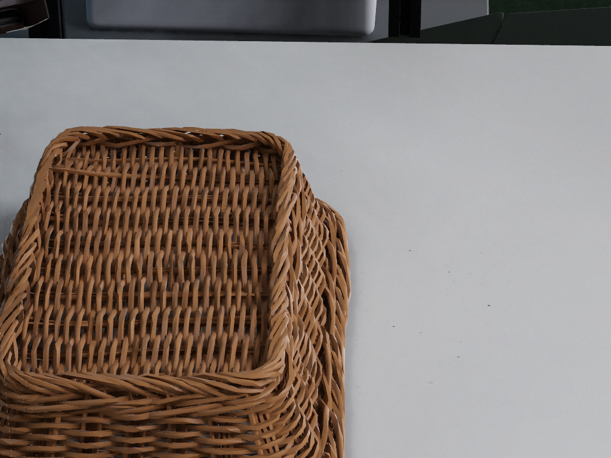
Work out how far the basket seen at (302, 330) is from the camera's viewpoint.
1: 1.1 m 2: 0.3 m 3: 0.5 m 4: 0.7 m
1
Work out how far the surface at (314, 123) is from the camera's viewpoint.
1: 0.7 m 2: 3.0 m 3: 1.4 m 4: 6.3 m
3
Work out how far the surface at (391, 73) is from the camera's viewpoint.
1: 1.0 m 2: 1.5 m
2
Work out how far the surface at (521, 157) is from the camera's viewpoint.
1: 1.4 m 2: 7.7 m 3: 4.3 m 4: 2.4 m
1
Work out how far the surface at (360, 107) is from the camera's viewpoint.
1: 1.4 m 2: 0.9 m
1
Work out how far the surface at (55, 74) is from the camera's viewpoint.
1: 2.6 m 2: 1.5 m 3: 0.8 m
2
